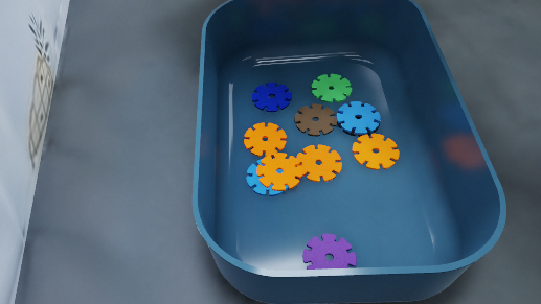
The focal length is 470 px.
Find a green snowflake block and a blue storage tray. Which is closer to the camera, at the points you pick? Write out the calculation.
Green snowflake block: pixel (324, 87), depth ≈ 37.9 cm
Blue storage tray: pixel (441, 230), depth ≈ 29.1 cm
Depths: 29.1 < 37.9
Answer: blue storage tray
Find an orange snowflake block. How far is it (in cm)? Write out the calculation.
Pixel: (311, 155)
Edge pixels: (302, 163), (341, 163)
Apparent size = 341 − 302 = 39 px
Real size ≈ 2.8 cm
Depth = focal length × real size ÷ apparent size = 470 × 2.8 ÷ 39 = 33.7 cm
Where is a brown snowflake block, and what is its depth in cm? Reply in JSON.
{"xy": [313, 130], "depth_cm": 35.2}
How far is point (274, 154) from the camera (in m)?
0.338
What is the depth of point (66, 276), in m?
0.301
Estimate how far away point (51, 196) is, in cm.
34.3
